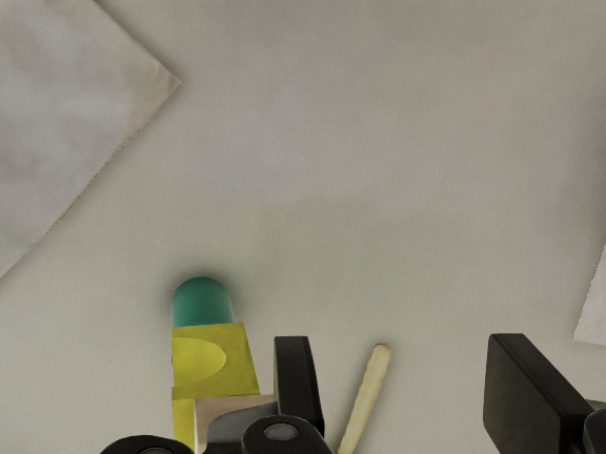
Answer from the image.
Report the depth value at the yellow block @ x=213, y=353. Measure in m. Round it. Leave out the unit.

0.30

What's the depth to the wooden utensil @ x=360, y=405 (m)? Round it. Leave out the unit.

0.40

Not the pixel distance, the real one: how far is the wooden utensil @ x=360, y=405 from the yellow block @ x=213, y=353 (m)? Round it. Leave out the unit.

0.13

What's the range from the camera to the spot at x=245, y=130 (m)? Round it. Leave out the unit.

0.36

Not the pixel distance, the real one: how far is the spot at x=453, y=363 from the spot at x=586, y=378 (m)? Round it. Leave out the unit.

0.08

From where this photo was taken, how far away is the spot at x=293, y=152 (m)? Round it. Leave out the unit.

0.36

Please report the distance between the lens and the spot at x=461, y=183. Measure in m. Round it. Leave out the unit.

0.38

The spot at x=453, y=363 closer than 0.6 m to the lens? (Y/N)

Y

